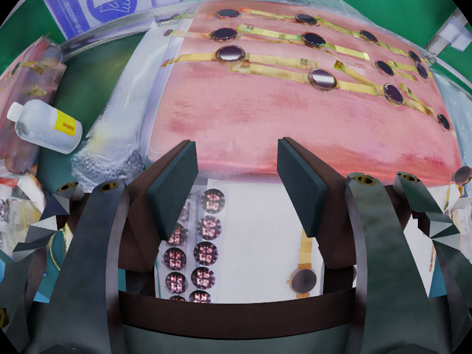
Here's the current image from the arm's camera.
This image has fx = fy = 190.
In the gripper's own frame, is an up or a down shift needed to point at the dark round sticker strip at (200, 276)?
Go down.
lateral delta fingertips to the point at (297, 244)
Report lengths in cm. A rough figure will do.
Roughly 8 cm right.
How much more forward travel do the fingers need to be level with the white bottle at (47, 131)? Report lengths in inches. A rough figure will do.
Roughly 4 in.
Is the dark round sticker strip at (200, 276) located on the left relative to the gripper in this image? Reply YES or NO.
YES
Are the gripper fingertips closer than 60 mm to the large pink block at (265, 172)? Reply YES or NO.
NO
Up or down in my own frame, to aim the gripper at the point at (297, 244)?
In the tool frame, pointing straight at the point at (297, 244) requires the gripper to move down.
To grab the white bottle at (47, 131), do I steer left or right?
For the white bottle at (47, 131), it's left.
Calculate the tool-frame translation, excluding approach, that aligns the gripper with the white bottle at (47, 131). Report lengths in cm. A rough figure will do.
The gripper should go 30 cm left and 2 cm up.
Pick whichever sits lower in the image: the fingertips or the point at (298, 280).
In the image, the point at (298, 280) appears lower than the fingertips.
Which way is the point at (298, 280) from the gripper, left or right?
Right, as far as I can tell.
